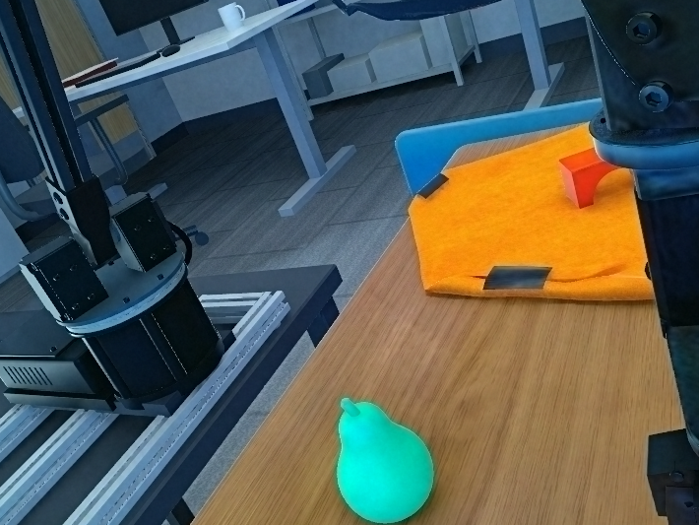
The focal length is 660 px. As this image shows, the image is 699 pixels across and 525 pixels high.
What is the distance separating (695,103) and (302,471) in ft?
0.89

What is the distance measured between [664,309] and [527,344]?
22.1 centimetres

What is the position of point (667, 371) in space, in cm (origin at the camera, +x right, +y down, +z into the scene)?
(14.7, 5.1, 30.7)

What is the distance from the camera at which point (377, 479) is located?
0.885 ft

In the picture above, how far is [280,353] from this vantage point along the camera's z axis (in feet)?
1.85

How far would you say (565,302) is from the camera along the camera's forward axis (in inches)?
15.00

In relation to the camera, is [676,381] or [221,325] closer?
[676,381]

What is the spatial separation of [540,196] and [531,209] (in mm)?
20

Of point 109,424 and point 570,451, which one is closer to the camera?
point 570,451

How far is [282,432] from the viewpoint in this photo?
1.211 ft

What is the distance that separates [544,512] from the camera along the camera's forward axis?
0.27 m

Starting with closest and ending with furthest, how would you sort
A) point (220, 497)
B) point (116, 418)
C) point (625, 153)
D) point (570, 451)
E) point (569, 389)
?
point (625, 153)
point (570, 451)
point (569, 389)
point (220, 497)
point (116, 418)

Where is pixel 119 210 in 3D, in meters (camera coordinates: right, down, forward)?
(-0.162, -0.037, 0.470)

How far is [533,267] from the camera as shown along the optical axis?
0.41 meters

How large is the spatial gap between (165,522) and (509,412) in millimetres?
1267

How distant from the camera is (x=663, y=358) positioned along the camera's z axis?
1.037 ft

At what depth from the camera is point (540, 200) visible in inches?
19.67
